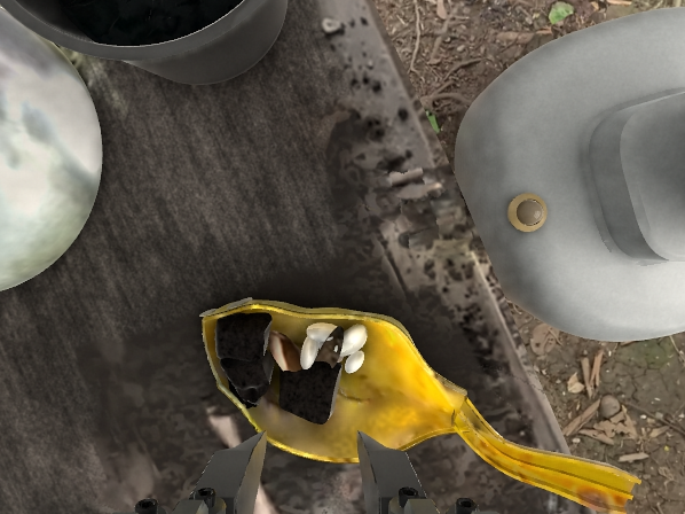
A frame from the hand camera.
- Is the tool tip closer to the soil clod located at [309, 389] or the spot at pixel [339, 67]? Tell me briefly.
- Looks like the soil clod located at [309, 389].
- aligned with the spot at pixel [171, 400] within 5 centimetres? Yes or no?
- No.
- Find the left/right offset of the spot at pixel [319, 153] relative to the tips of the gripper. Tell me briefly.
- That's 0.3 centimetres right.
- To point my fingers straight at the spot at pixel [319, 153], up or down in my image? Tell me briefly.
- Shift up.
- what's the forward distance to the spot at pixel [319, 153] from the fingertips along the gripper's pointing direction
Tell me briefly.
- About 7.1 centimetres.
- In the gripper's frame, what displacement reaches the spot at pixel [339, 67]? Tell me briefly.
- You'd move 1.6 centimetres right, 19.1 centimetres up and 6.3 centimetres forward.
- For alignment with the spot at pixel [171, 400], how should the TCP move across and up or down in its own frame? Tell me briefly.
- Go 9.1 centimetres left and 1.6 centimetres down.
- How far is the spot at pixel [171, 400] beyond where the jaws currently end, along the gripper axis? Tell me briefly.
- Roughly 9.5 centimetres ahead of the tips.
